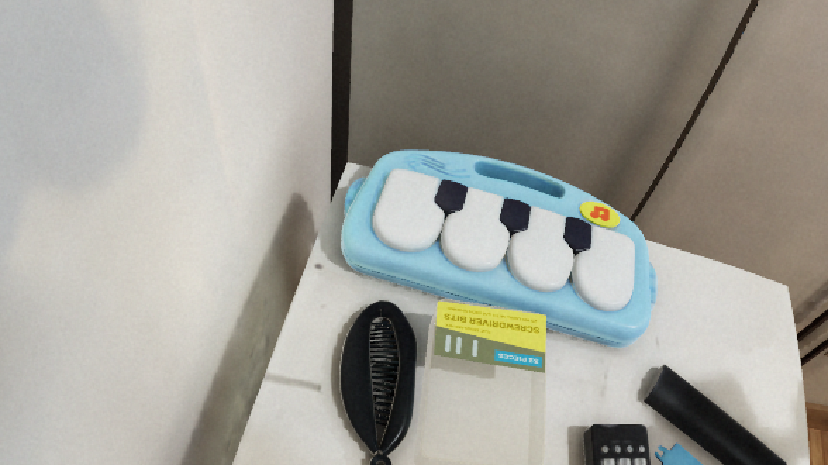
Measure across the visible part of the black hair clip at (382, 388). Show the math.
True span ≈ 5.3 cm
Edges: (339, 388), (415, 388)
Apparent span = 415 - 339 = 76 px
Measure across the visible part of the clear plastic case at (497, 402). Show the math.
True span ≈ 8.7 cm
Edges: (421, 393), (546, 408)
Apparent span = √((546 - 421)² + (408 - 393)²) = 126 px
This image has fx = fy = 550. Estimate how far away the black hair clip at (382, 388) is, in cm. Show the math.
Depth = focal length × true span / apparent span = 550 × 5.3 / 76 = 38.4 cm
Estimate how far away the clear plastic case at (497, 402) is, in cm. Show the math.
Depth = focal length × true span / apparent span = 550 × 8.7 / 126 = 38.0 cm
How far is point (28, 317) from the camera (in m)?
0.208
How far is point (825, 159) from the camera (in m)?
0.490
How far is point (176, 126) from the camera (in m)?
0.303
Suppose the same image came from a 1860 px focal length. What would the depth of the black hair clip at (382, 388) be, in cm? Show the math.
Depth = focal length × true span / apparent span = 1860 × 5.3 / 76 = 129.7 cm
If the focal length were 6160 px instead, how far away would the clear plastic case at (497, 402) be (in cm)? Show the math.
Depth = focal length × true span / apparent span = 6160 × 8.7 / 126 = 425.3 cm
